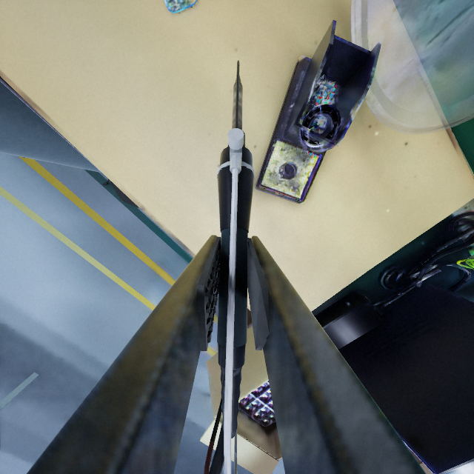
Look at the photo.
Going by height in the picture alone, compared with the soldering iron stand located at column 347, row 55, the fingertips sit lower.
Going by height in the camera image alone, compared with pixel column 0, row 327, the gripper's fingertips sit higher.
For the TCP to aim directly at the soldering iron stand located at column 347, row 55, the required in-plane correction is 11.1 centimeters right and 16.5 centimeters up.
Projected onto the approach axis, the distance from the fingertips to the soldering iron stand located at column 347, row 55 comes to 10.1 centimeters.
